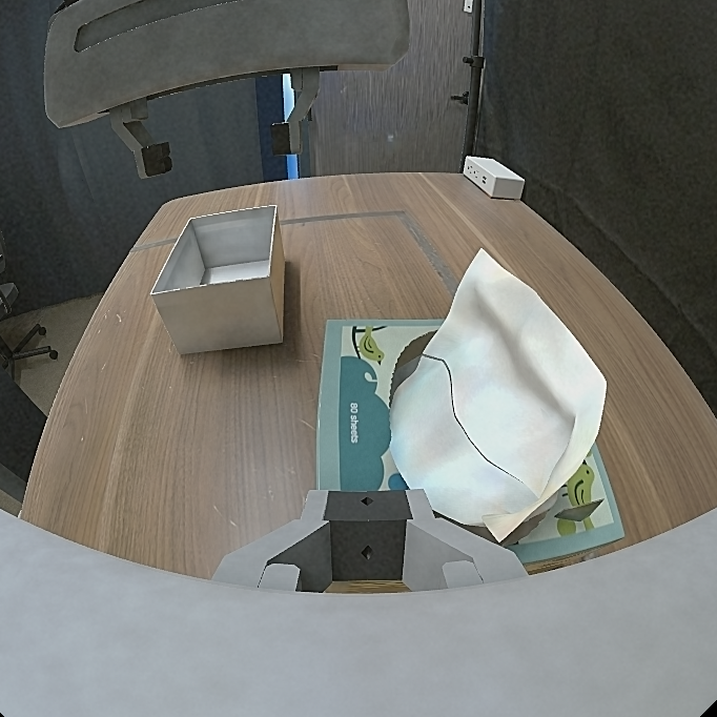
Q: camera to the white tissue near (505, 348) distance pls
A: The photo places the white tissue near (505, 348) at a depth of 10.0 cm.
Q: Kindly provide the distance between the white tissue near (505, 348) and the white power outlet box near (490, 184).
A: As the crow flies, the white tissue near (505, 348) to the white power outlet box near (490, 184) is 62.1 cm.
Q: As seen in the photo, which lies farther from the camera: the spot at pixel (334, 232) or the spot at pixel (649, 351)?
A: Depth comparison of the spot at pixel (334, 232) and the spot at pixel (649, 351): the farther is the spot at pixel (334, 232).
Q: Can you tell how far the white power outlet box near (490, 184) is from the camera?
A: Judging by eye, the white power outlet box near (490, 184) is 58.2 cm from the camera.
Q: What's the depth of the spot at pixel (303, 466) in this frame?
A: From the viewpoint of this photo, the spot at pixel (303, 466) is 24.8 cm away.
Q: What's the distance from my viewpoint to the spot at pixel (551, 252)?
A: The distance between the lens and the spot at pixel (551, 252) is 46.3 cm.
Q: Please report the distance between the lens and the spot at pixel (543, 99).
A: Measured from the camera, the spot at pixel (543, 99) is 43.6 cm away.
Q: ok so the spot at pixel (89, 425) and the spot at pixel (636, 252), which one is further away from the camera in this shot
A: In terms of distance to the camera, between the spot at pixel (89, 425) and the spot at pixel (636, 252) the larger belongs to the spot at pixel (636, 252).
